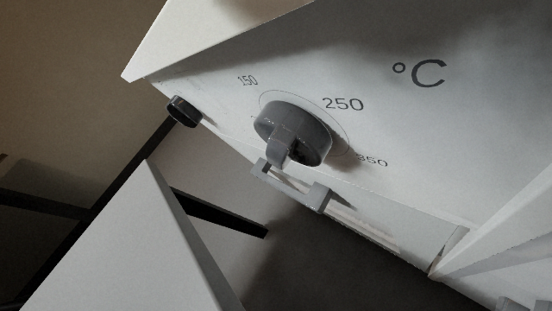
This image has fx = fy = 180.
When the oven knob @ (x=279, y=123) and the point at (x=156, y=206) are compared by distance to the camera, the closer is the oven knob @ (x=279, y=123).
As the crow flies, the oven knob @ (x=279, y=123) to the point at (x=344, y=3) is 1.7 inches.
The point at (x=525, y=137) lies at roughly 1.4 inches from the camera.
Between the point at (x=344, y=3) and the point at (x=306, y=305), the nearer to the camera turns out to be the point at (x=344, y=3).
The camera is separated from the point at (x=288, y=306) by 18.8 inches.
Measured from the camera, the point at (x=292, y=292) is 19.3 inches away.
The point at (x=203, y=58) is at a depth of 3.3 inches.
